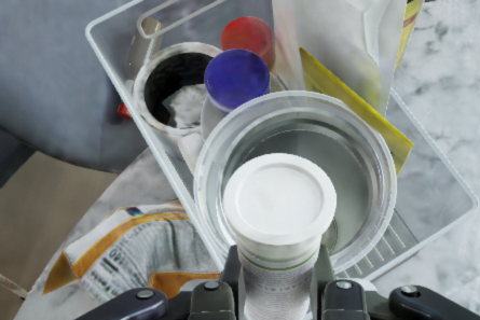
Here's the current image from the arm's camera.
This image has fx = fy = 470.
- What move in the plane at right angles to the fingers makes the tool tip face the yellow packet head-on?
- You'd go 35 mm to the right and 65 mm up.
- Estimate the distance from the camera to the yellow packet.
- 270 mm, roughly.
